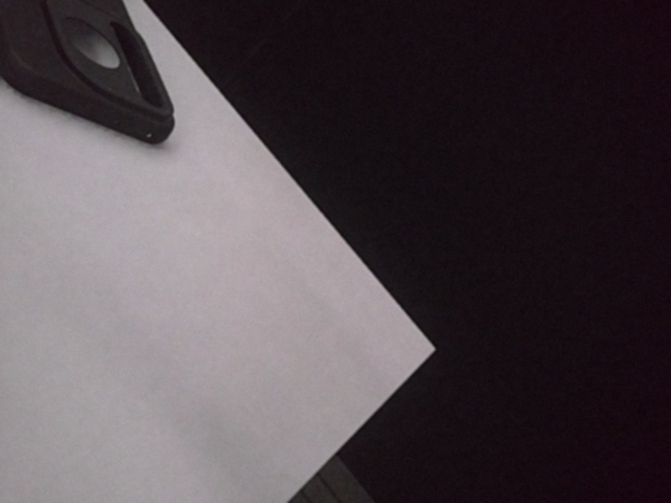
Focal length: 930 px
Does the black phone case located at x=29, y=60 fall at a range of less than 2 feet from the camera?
Yes.
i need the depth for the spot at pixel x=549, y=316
4.8 feet.
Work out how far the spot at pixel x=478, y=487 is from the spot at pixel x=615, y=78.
2.3 feet.
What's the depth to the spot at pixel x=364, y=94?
4.9 feet.
